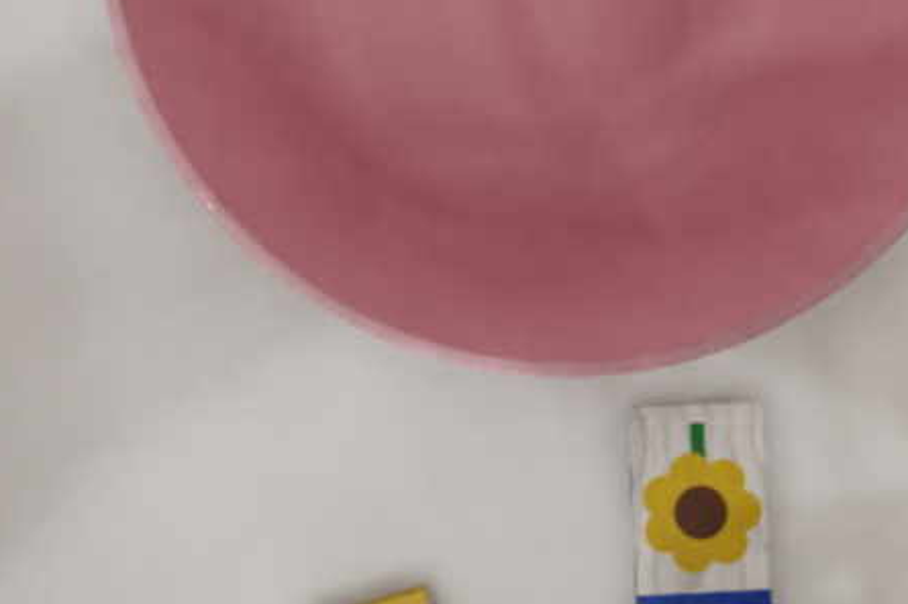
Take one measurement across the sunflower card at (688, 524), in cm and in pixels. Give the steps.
Real span ≈ 3.0 cm
Opposite edges: (632, 527), (766, 521)
Apparent span = sqrt((766 - 632)^2 + (527 - 521)^2) = 134 px
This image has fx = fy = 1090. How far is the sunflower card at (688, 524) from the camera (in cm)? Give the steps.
Depth = focal length * real span / apparent span = 1090 * 3.0 / 134 = 24.4 cm
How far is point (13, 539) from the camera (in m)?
0.245
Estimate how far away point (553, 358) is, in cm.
17.5
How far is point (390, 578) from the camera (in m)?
0.246
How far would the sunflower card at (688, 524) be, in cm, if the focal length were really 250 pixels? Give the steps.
Depth = focal length * real span / apparent span = 250 * 3.0 / 134 = 5.6 cm
